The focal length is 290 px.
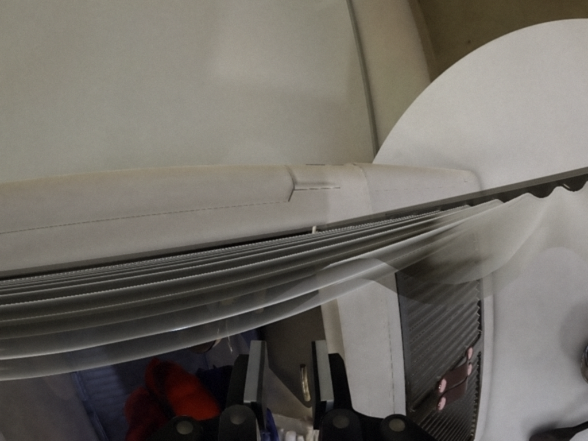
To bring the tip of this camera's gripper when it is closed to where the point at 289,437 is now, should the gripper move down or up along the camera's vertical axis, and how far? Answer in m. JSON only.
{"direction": "down", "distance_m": 0.151}

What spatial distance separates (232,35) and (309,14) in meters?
0.24

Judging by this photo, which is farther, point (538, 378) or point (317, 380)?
point (538, 378)

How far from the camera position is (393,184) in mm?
214

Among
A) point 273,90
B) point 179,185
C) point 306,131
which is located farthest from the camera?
point 306,131

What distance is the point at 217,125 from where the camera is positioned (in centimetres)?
44.5

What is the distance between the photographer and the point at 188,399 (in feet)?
0.66

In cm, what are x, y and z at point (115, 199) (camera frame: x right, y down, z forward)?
(-7.4, -0.9, 10.2)

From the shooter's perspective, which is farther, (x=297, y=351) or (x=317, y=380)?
(x=297, y=351)

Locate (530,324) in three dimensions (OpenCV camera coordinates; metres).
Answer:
(0.338, 0.148, 0.291)

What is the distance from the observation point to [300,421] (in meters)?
0.26

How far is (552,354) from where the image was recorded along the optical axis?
256 millimetres

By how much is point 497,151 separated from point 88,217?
1.446 feet

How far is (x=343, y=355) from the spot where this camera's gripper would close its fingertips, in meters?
0.06

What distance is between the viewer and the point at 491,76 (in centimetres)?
30.3

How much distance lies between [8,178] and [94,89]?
0.18m

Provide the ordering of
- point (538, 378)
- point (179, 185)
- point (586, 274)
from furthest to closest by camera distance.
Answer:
point (538, 378)
point (586, 274)
point (179, 185)

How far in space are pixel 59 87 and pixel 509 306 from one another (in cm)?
73.2

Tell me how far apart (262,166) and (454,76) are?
379mm

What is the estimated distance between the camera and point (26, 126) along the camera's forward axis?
0.857ft

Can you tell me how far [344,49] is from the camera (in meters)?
0.64

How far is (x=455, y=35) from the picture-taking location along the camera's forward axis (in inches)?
35.10

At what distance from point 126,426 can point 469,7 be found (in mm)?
1619

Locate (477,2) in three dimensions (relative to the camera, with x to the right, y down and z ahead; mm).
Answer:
(759, -903, 760)

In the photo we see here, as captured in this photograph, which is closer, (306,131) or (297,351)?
(297,351)

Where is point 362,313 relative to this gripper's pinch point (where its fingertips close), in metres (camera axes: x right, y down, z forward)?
(0.046, -0.001, 0.052)

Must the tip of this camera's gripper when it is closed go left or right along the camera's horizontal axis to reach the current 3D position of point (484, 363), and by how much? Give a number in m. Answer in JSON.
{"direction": "right", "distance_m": 0.278}
